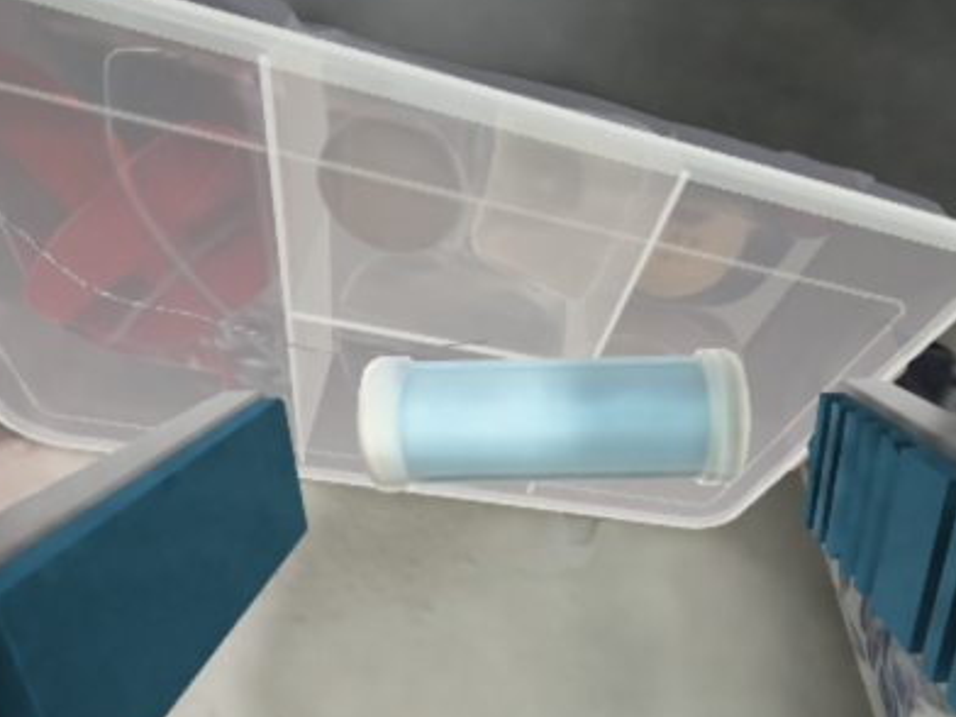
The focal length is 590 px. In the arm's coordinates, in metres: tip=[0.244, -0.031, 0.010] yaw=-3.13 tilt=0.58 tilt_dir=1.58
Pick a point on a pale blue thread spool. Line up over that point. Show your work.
Pale blue thread spool: pixel (684, 406)
Spot straight below the gripper: (550, 417)
Offset right in the image ~ 0.021 m
Offset up in the image ~ 0.001 m
Image right, in the arm's axes = (cos(yaw), sin(yaw)) = (cos(-3.13), sin(-3.13)) = (-1.000, -0.012)
Image up, in the arm's axes = (-sin(yaw), cos(yaw)) = (0.012, -1.000)
Move = offset right * image right + offset up * image up = 0.021 * (-1.000, -0.012) + 0.001 * (0.012, -1.000) = (-0.021, -0.001) m
Target = tip + move = (0.244, -0.031) + (-0.021, -0.001) = (0.223, -0.032) m
Distance to move = sqrt((-0.021)**2 + (-0.001)**2) = 0.021 m
Lined up before moving (within 0.02 m)? 0.021 >= 0.02, so no
